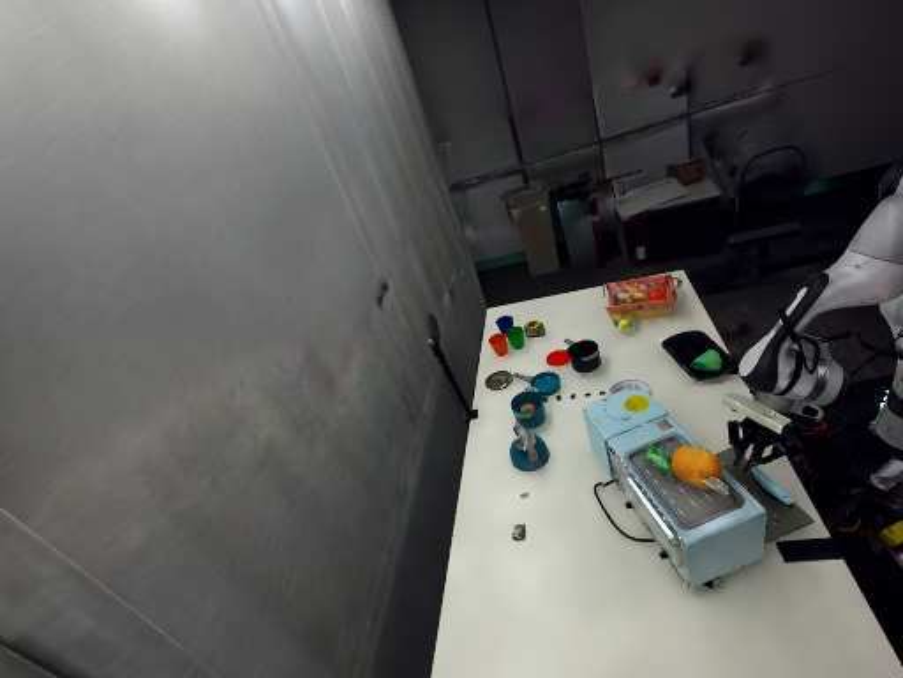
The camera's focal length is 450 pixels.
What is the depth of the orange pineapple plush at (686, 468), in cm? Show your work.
True span ≈ 7.5 cm
Edge pixels: (681, 480), (697, 448)
Span in pixels = √((697 - 681)² + (480 - 448)²) = 36 px
Distance from the camera = focal length · true span / span in pixels = 450 · 7.5 / 36 = 93.8 cm
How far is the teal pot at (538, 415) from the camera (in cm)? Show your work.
True span ≈ 13.6 cm
Edge pixels: (522, 391), (536, 427)
Span in pixels = √((536 - 522)² + (427 - 391)²) = 39 px
Distance from the camera = focal length · true span / span in pixels = 450 · 13.6 / 39 = 156.9 cm
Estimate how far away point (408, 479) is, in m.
1.745
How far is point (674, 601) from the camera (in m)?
1.008
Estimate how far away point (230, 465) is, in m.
0.963
